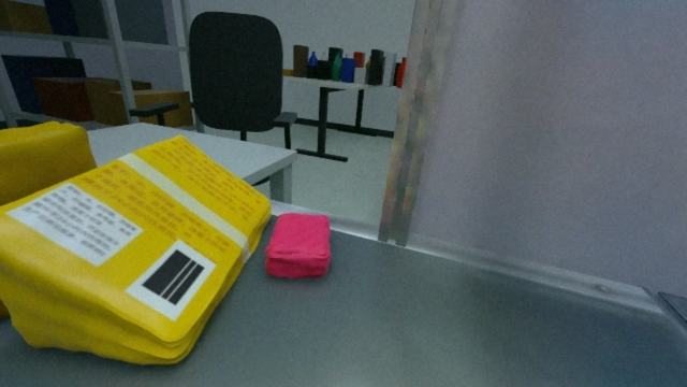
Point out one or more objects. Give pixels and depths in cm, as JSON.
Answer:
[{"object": "pink packet", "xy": [308, 254], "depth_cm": 23.1}, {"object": "yellow packet", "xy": [89, 263], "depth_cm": 15.3}]

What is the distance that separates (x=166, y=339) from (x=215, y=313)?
0.045 meters

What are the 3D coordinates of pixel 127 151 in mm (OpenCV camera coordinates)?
(-456, -89, 606)

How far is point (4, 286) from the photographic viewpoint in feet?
0.476

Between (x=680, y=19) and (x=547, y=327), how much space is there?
0.237 meters

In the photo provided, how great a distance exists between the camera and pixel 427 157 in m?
0.292

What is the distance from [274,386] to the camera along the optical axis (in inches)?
6.24

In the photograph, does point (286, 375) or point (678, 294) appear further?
point (678, 294)

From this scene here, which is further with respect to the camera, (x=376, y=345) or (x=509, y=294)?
(x=509, y=294)

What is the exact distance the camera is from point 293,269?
23.3 centimetres

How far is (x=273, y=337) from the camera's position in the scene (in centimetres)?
18.6

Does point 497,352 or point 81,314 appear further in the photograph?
point 497,352

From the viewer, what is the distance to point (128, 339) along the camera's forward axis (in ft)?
0.506

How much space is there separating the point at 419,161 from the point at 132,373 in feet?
0.801

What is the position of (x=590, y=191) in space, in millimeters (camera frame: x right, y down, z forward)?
(221, -1, 257)

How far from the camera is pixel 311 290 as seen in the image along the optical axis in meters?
0.227

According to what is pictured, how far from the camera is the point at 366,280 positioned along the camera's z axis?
24.4 centimetres

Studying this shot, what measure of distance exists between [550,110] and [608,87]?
40 millimetres
